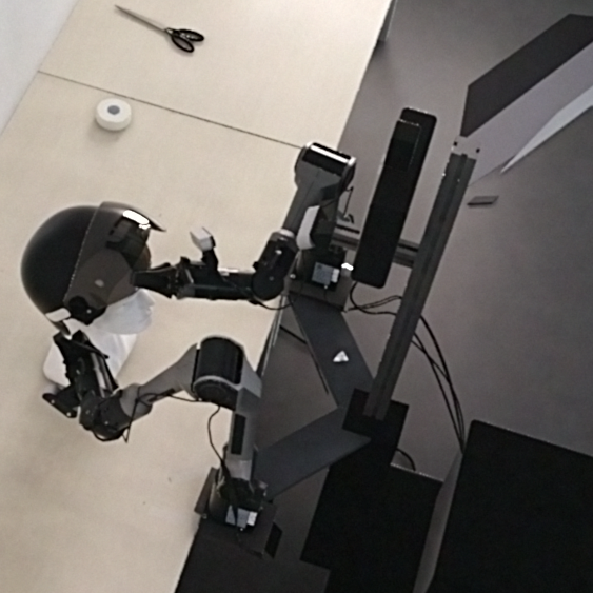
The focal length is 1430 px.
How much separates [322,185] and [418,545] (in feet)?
3.235

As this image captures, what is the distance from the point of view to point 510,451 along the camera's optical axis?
2.921 meters

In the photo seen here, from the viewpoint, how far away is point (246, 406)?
2251 millimetres

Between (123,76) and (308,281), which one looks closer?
(308,281)

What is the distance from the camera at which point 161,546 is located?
2487mm

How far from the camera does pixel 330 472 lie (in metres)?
2.807

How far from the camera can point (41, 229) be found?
8.089ft

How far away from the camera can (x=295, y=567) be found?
3.354 meters

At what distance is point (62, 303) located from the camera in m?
2.421

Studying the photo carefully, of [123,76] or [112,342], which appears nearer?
[112,342]

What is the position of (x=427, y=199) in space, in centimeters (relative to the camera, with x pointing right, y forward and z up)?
(37.8, 418.5, 28.0)

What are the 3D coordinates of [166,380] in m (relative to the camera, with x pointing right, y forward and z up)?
(-0.203, 2.233, -0.132)

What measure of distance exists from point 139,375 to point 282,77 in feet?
3.005

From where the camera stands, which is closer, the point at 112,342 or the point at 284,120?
the point at 112,342

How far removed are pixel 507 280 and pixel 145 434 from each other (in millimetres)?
1675

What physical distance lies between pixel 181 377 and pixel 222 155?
1005 millimetres

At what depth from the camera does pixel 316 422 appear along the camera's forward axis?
2.690 meters

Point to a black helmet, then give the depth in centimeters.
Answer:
(72,251), 239.2 centimeters
